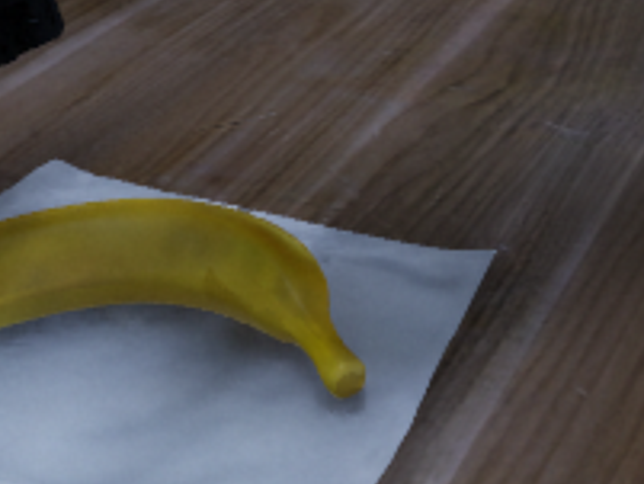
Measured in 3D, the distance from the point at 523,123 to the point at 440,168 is 5.9 cm.
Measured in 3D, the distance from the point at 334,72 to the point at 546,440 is 28.5 cm.
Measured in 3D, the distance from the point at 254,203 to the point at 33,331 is 11.8 cm.
